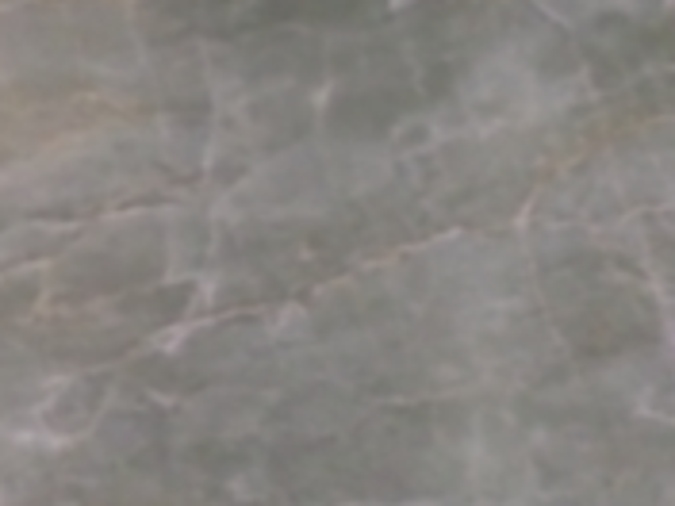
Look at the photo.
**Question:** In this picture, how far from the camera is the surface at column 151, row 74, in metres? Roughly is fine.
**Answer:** 0.34 metres

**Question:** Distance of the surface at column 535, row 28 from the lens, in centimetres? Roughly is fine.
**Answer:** 33 centimetres

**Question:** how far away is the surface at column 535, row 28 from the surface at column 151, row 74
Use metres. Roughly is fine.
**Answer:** 0.07 metres

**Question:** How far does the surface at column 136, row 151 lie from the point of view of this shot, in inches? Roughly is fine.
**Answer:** 13 inches

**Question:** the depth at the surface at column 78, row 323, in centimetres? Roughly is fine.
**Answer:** 33 centimetres

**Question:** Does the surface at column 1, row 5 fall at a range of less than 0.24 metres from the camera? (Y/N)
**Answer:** N

